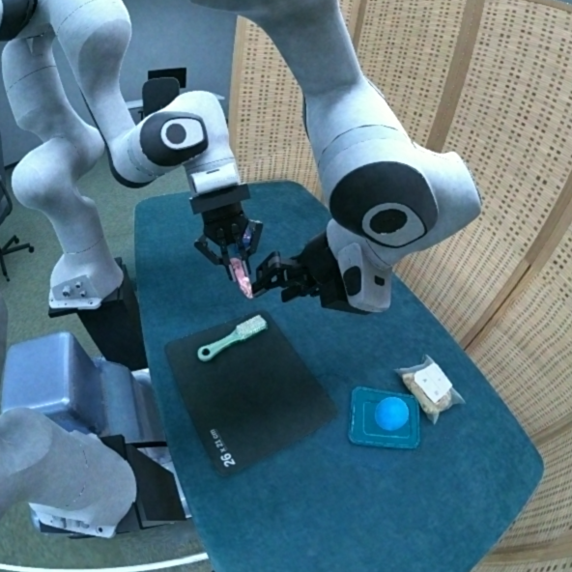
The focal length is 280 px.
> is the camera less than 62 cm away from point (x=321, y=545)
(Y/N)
Y
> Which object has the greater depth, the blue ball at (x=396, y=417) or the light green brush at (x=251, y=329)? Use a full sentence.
Between the blue ball at (x=396, y=417) and the light green brush at (x=251, y=329), the one lying at greater depth is the light green brush.
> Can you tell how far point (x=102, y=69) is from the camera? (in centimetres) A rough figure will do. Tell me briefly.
The distance from the camera to point (x=102, y=69) is 27 cm.
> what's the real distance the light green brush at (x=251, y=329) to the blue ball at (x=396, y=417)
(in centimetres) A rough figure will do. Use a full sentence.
Measured in 3D, the distance from the light green brush at (x=251, y=329) to the blue ball at (x=396, y=417) is 33 cm.
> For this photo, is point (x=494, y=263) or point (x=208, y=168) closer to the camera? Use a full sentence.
Comparing how far point (x=494, y=263) and point (x=208, y=168) are from the camera, the nearer is point (x=208, y=168).
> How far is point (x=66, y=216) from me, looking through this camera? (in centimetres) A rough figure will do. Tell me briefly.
The range from the camera to point (x=66, y=216) is 44 cm.
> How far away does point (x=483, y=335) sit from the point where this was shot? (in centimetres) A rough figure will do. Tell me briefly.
Point (x=483, y=335) appears at a camera distance of 76 cm.
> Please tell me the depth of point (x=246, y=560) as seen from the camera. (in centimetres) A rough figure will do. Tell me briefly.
The distance from the camera to point (x=246, y=560) is 28 cm.
